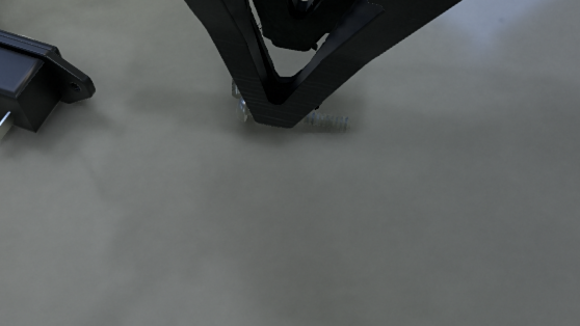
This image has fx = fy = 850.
camera range to pixel [325, 79] = 21.1 centimeters
pixel [227, 36] depth (from camera) = 20.4 centimeters
pixel [307, 81] range from camera = 21.3 centimeters
depth at pixel [33, 72] = 24.3 centimeters
pixel [37, 109] z distance from camera = 24.9 centimeters
pixel [34, 128] depth from viewpoint = 25.0 centimeters
measured distance pixel [37, 109] to pixel [307, 81] = 8.5 centimeters
